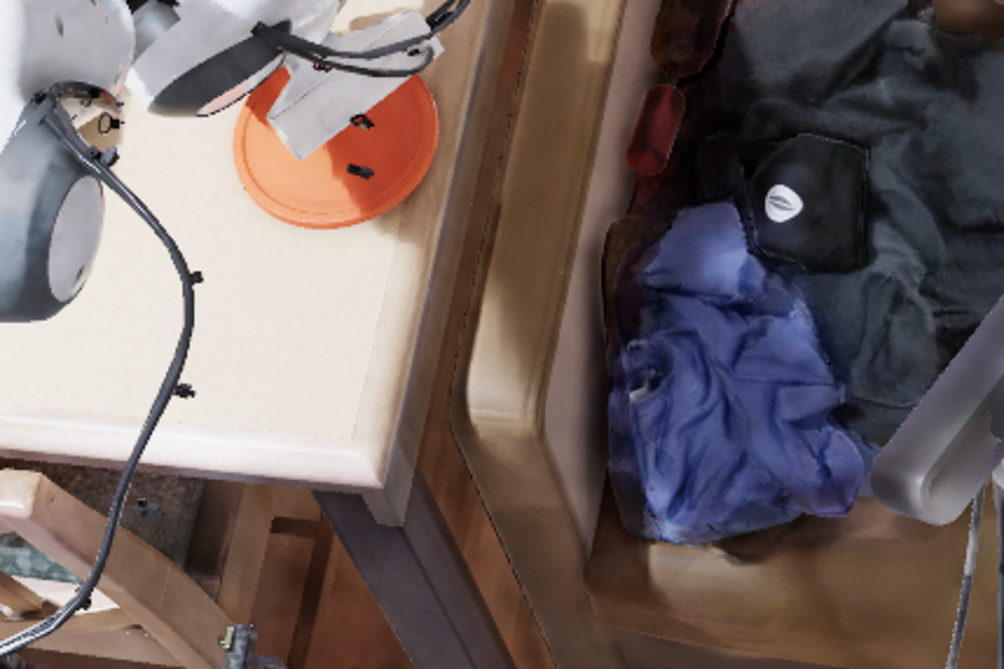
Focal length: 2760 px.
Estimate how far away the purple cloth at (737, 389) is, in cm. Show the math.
Physical size ≈ 24.9 cm
Edge pixels: (706, 204), (757, 505)
Size in pixels = √((757 - 706)² + (505 - 204)²) = 305 px
Distance = focal length · physical size / size in pixels = 2760 · 24.9 / 305 = 225.3 cm
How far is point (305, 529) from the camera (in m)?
2.601
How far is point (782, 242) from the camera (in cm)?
217.8
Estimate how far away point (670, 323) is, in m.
2.189
